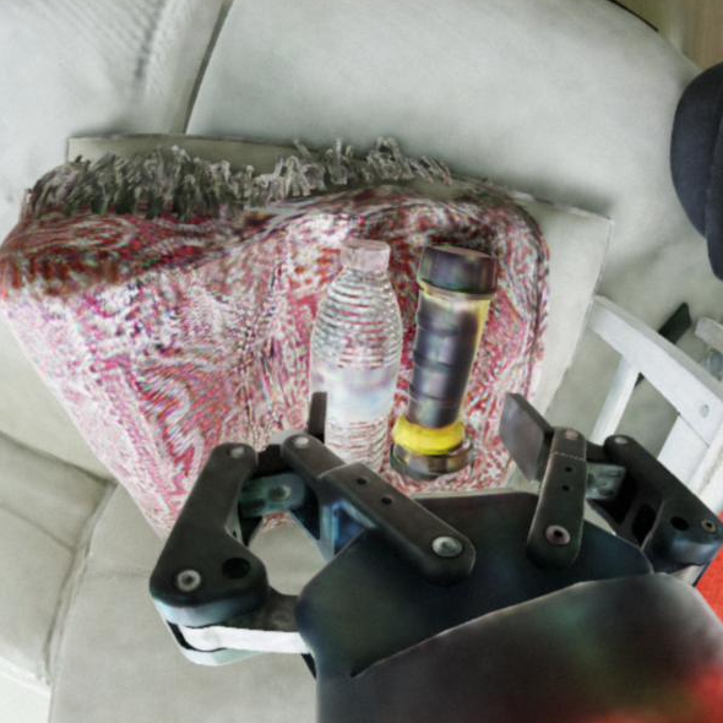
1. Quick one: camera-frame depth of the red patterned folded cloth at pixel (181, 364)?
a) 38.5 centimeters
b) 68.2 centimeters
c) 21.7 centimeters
c) 21.7 centimeters
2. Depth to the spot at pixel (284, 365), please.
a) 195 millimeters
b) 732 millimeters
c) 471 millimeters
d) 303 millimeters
d) 303 millimeters
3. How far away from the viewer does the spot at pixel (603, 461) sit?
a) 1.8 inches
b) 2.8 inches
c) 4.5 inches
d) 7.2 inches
c) 4.5 inches
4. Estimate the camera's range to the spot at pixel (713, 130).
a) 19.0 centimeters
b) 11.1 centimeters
a) 19.0 centimeters
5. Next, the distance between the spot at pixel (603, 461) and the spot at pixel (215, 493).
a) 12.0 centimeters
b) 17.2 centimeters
a) 12.0 centimeters
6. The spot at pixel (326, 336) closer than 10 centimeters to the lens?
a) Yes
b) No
b) No
